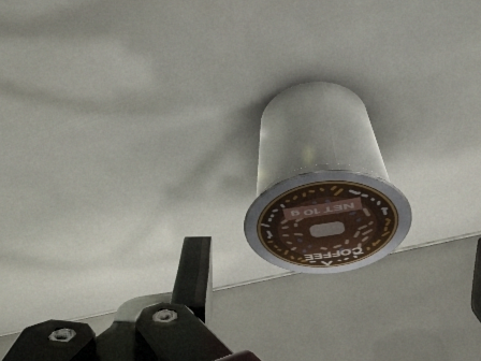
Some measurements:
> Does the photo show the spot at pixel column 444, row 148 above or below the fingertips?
above
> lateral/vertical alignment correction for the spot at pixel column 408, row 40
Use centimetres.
right 2.5cm / up 5.8cm
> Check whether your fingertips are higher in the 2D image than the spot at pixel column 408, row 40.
no
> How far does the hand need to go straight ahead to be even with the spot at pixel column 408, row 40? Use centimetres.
~3.7cm
